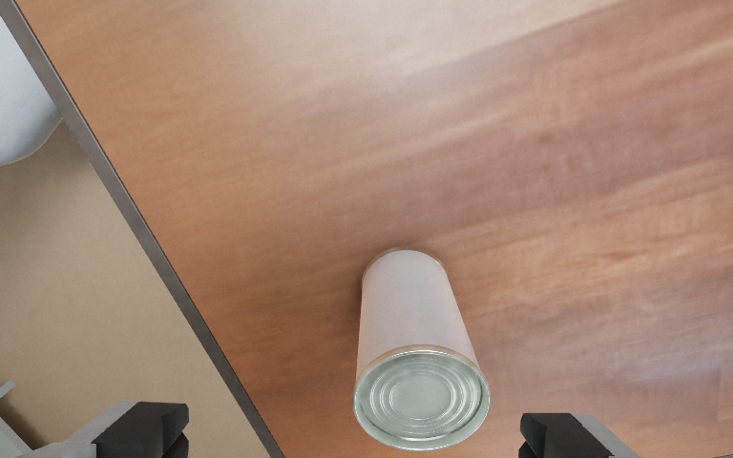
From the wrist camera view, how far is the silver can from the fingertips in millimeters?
56
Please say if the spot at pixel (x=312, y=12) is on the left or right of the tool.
left
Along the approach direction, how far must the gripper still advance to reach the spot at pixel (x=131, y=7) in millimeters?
92
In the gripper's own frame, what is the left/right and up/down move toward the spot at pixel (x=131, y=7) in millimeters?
left 107 and up 148
